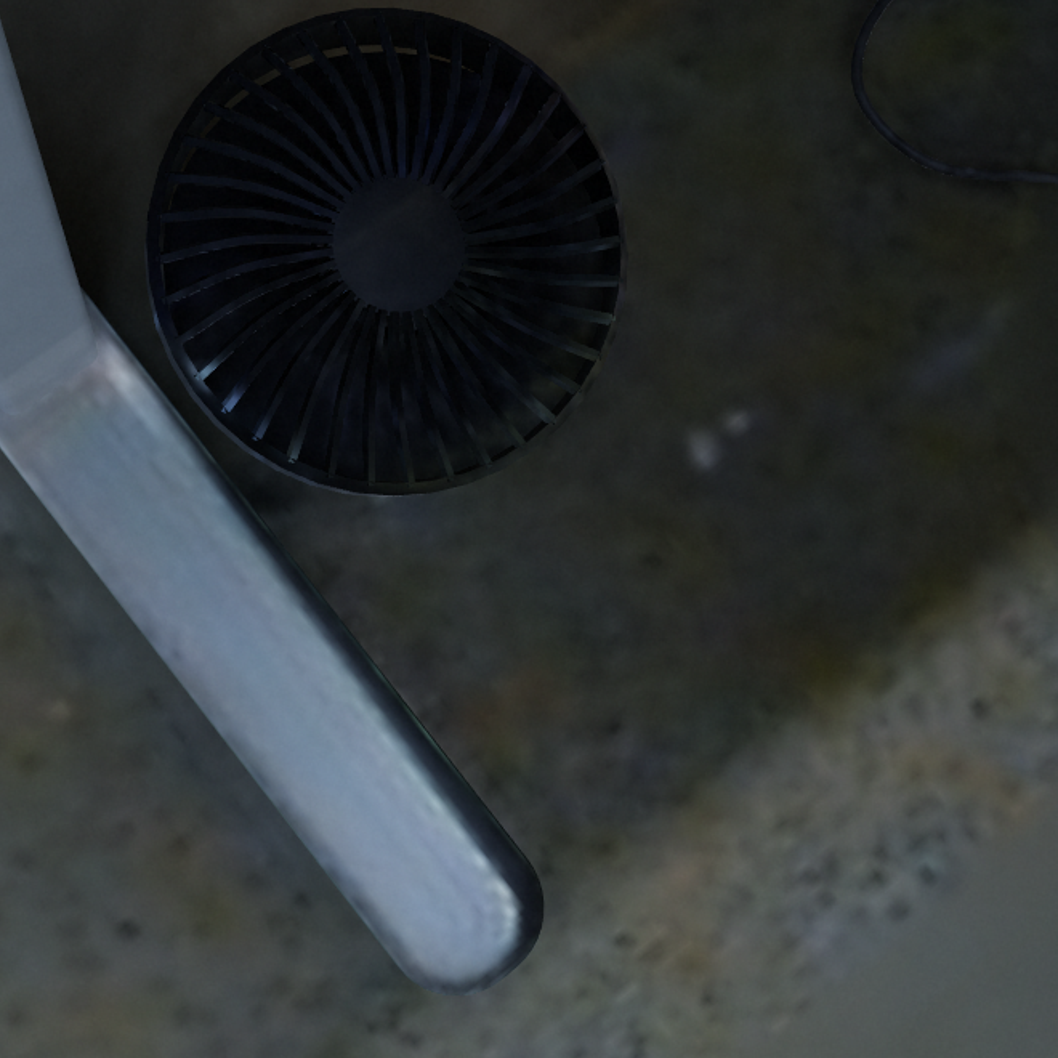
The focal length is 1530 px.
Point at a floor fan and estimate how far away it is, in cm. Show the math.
Location: (407, 214)
Edges: (386, 8), (386, 496)
Apparent size = 496 − 8 = 488 px
Actual size ≈ 20.6 cm
Distance from the camera = focal length × actual size / apparent size = 1530 × 20.6 / 488 = 64.6 cm
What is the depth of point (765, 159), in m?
0.745
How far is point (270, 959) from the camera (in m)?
0.677
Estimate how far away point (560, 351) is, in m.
0.667
